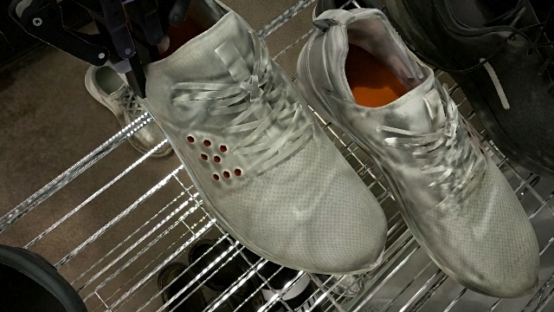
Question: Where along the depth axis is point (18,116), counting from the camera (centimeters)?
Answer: Close to 134.4 centimetres.

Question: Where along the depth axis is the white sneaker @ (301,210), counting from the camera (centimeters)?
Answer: Close to 39.5 centimetres.

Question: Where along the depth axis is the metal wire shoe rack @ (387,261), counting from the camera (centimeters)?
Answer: Close to 123.9 centimetres.

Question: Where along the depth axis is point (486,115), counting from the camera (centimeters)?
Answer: Close to 54.7 centimetres.

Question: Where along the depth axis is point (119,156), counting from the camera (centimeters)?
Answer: Close to 135.8 centimetres.

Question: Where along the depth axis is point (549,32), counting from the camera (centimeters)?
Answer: Close to 52.2 centimetres.

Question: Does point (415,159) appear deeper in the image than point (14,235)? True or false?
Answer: False

